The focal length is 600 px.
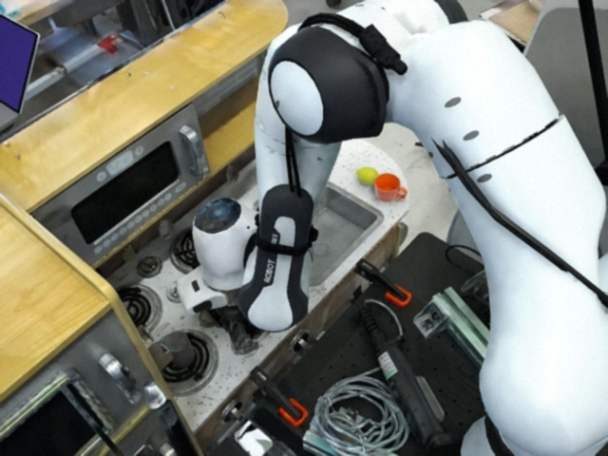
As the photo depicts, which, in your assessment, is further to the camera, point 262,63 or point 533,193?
point 262,63

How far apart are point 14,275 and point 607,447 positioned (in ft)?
2.331

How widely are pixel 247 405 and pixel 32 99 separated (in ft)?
6.397

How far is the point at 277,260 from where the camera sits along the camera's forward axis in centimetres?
74.8

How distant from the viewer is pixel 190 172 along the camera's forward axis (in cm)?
104.5

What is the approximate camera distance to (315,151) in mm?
675

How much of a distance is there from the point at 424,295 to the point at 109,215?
1.764 ft

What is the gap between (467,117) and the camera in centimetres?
46.3

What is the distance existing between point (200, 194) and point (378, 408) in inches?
26.78

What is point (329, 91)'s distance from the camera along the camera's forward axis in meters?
0.491

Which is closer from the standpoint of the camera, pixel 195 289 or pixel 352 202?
pixel 195 289

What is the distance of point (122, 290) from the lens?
121.3 centimetres

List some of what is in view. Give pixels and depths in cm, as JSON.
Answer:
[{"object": "microwave door", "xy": [80, 219], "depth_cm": 91.6}, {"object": "coiled grey cable", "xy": [346, 446], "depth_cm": 79.4}, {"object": "enabling switch", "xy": [414, 408], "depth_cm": 84.7}, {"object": "orange-red cup", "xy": [389, 189], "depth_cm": 136.5}]

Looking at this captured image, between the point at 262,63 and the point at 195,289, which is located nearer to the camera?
the point at 195,289

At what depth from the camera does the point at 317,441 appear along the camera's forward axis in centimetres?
82.2

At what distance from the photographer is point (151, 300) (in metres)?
1.206

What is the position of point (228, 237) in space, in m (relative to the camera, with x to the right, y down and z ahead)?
(-0.105, 0.013, 0.835)

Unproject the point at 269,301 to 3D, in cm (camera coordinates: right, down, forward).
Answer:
(-4.6, 9.7, 79.2)
